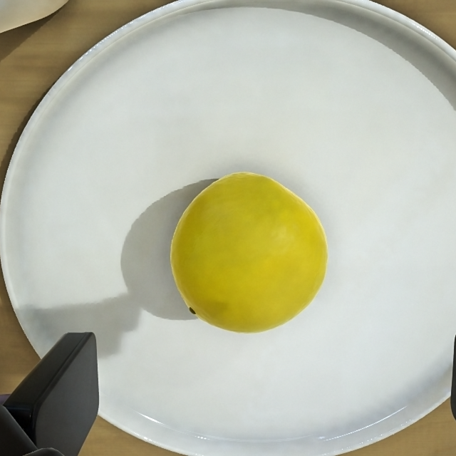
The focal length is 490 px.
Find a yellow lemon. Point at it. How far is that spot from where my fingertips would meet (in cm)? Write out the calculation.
Where the fingertips would meet: pixel (273, 347), depth ≈ 13.2 cm
Yellow lemon: pixel (254, 232), depth ≈ 19.5 cm
Ahead = object depth - fingertip depth = 19.5 - 13.2 = 6.3 cm
Right of the fingertips ≈ -0.3 cm
Down from the fingertips ≈ -3.0 cm
Distance = √(ahead² + right² + down²) = √(6.3² + (-0.3)² + (-3.0)²) = 7.0 cm
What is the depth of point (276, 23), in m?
0.22
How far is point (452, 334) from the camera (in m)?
0.29
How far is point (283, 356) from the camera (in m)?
0.29
